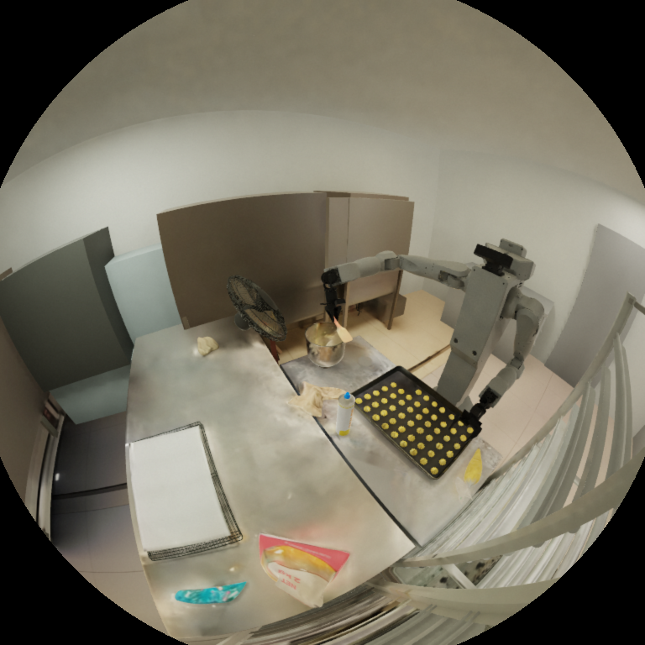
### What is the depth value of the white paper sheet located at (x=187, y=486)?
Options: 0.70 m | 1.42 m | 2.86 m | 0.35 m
0.70 m

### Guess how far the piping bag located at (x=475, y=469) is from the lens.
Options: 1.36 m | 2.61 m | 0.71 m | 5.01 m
0.71 m

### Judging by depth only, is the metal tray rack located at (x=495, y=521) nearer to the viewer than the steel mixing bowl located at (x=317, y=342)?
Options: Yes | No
Yes

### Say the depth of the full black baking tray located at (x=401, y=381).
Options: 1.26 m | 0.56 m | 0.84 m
1.26 m

